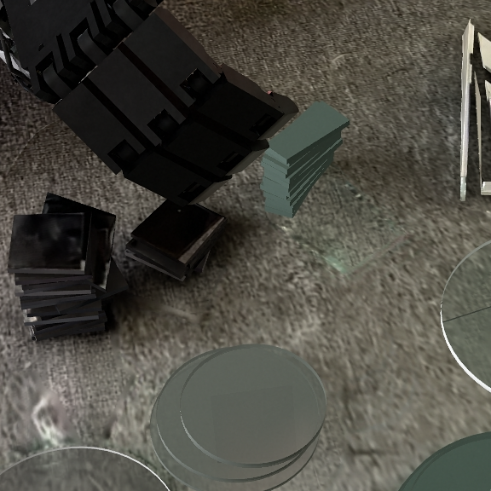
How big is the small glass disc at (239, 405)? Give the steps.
True span ≈ 9.9 cm
Edge pixels: (179, 405), (326, 405)
Span in pixels = 326 − 179 = 147 px
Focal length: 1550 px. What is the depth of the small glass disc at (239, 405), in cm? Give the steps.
Distance from the camera = focal length × true span / span in pixels = 1550 × 9.9 / 147 = 104.4 cm
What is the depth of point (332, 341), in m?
1.103
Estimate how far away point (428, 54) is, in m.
1.303
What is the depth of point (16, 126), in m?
1.251
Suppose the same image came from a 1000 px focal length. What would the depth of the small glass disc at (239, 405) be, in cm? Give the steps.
Distance from the camera = focal length × true span / span in pixels = 1000 × 9.9 / 147 = 67.3 cm
